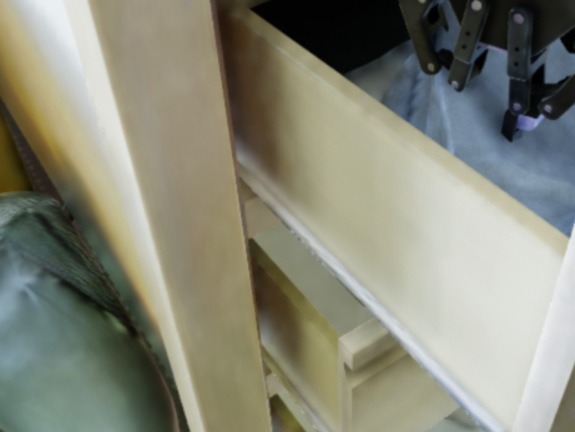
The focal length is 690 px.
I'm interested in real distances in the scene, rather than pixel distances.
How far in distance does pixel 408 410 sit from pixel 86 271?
44.4cm

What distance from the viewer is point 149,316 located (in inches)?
28.43

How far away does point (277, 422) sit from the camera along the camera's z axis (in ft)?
2.708

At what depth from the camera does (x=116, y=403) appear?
2.374ft

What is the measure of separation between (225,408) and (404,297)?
250 millimetres

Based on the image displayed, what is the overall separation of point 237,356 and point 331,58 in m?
0.276

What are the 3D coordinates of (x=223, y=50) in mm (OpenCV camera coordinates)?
(-46, -119, 502)

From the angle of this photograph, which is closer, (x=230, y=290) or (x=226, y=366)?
(x=230, y=290)

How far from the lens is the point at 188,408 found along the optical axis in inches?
24.95

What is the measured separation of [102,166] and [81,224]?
356mm

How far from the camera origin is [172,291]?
1.592 ft

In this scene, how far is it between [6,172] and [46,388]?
24.84 inches

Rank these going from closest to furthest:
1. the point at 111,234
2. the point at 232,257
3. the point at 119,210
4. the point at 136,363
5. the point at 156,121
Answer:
1. the point at 156,121
2. the point at 232,257
3. the point at 119,210
4. the point at 111,234
5. the point at 136,363

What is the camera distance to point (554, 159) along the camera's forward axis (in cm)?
45.2

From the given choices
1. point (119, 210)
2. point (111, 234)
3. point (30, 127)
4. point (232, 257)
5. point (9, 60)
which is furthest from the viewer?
point (30, 127)

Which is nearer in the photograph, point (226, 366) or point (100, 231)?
point (226, 366)

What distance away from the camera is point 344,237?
45.8cm

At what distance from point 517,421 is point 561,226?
4.67 inches

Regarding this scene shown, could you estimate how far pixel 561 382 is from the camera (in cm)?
30.8

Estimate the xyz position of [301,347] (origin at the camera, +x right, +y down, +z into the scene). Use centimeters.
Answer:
(1.3, 12.0, 63.3)

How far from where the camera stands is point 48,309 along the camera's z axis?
779mm

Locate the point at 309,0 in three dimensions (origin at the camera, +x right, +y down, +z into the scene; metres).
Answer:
(0.021, -0.205, 0.659)
